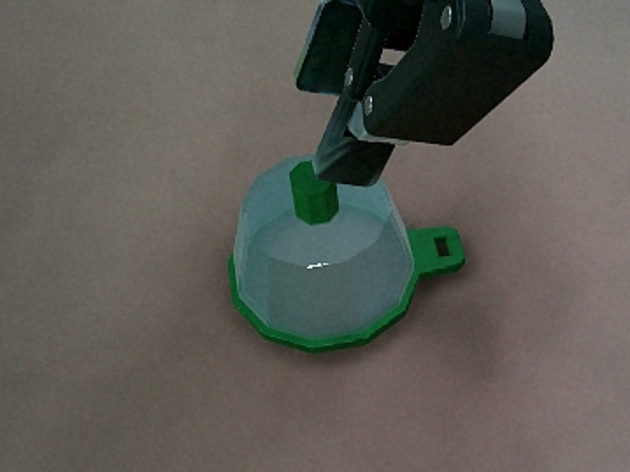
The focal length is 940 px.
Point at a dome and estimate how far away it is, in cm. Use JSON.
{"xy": [367, 264], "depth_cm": 34.5}
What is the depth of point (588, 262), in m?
0.393
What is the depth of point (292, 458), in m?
0.339
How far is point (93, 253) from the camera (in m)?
0.388
